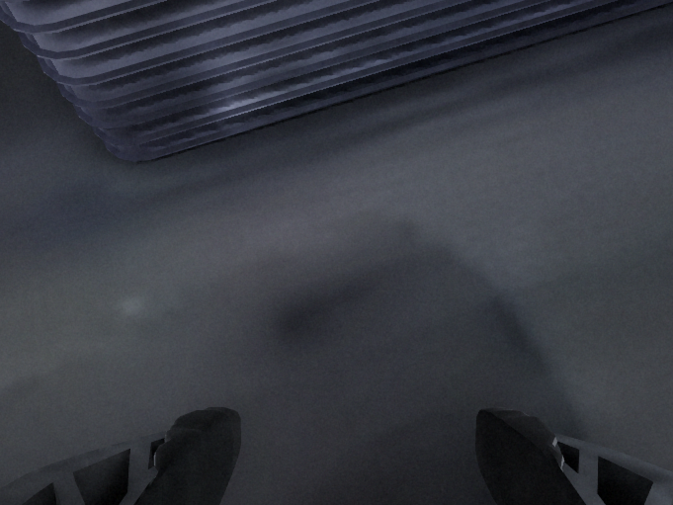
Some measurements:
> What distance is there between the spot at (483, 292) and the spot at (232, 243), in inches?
2.7 in
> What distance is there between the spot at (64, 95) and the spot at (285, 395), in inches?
3.6 in
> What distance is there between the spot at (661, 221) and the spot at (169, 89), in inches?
5.1 in
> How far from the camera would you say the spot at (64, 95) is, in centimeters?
16.0 cm
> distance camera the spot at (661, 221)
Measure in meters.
0.168 m
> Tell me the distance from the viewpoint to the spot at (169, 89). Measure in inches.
6.2 in
